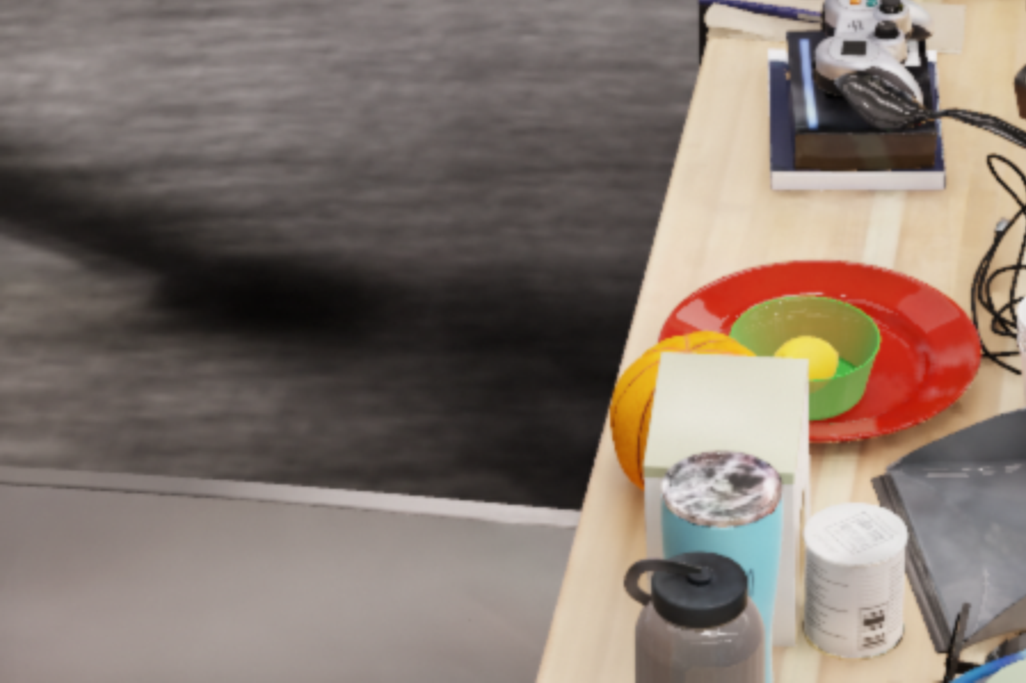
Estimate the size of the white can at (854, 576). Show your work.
Real size ≈ 11.5 cm
Endpoints: (852, 659), (856, 502)
Size in the image = sqrt((856 - 852)^2 + (659 - 502)^2) = 157 px
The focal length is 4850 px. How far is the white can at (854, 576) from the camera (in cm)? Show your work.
Depth = focal length * real size / size in the image = 4850 * 11.5 / 157 = 355.3 cm
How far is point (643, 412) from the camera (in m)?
3.694
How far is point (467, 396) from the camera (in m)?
5.584
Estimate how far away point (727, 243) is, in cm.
405.8
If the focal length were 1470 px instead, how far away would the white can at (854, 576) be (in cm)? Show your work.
Depth = focal length * real size / size in the image = 1470 * 11.5 / 157 = 107.7 cm
